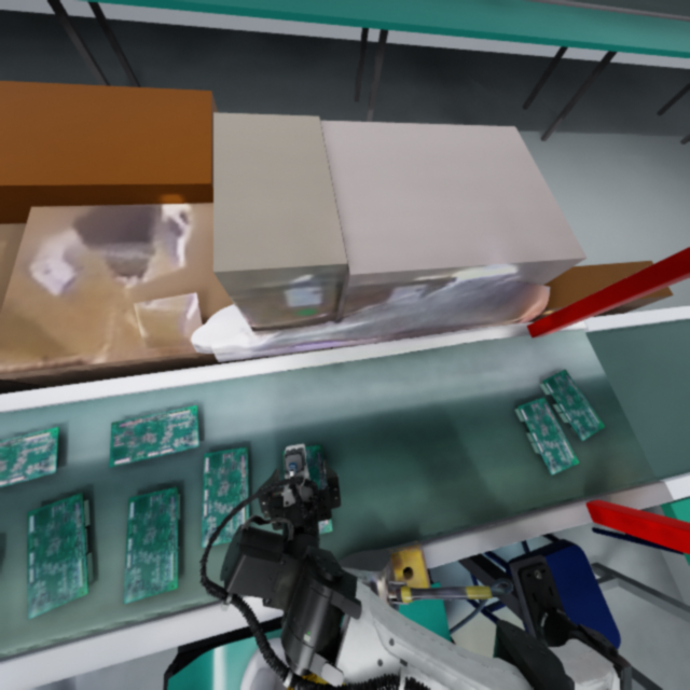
Is the spot at pixel <266, 569> or the green circuit board seen at <566, 399> the nearer one? Tell me briefly. -> Going with the spot at pixel <266, 569>.
How far does the camera sit from the spot at pixel <520, 190>, in inches? Tell me briefly. -> 22.0 in or so.
How much further away from here is the spot at pixel <454, 132> than the spot at pixel <77, 427>, in inches? Tell me briefly. -> by 3.4 in
From the camera, how far is the grey-green conveyor belt seen at <458, 432>, in inches? Tell me briefly. -> Around 23.7 in.
How far apart are the grey-green conveyor belt seen at <458, 432> and the green circuit board seen at <566, 399> in real space, point to point, in inches? Answer in a sentence. -> I get 12.3 in.
